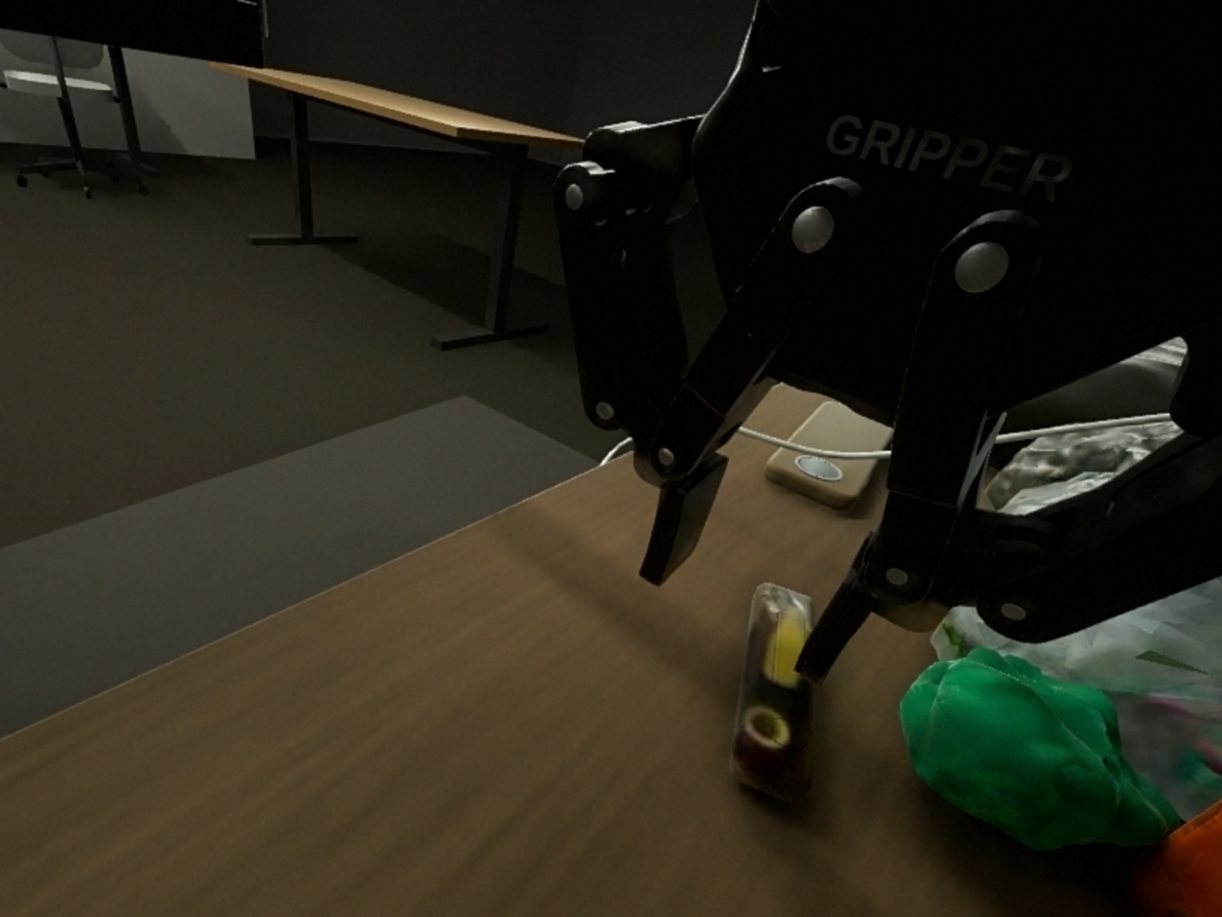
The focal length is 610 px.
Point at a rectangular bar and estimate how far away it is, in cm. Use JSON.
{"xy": [780, 742], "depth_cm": 20.0}
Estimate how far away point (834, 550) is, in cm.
33.3
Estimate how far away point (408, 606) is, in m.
0.245
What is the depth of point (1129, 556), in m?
0.094
